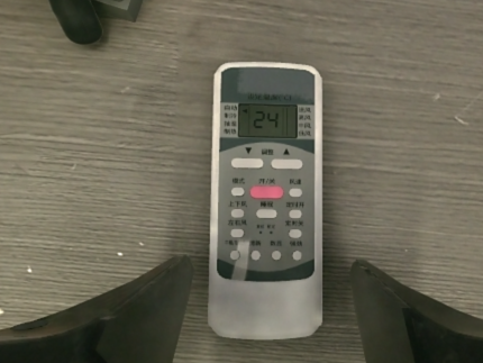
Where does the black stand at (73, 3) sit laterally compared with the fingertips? 8.9 cm to the left.
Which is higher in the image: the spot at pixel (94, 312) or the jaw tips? The jaw tips.
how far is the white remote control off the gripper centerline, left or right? 0.4 cm to the right.
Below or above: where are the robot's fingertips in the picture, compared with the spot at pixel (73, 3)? Below.
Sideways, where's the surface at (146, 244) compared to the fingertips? 6.5 cm to the left.
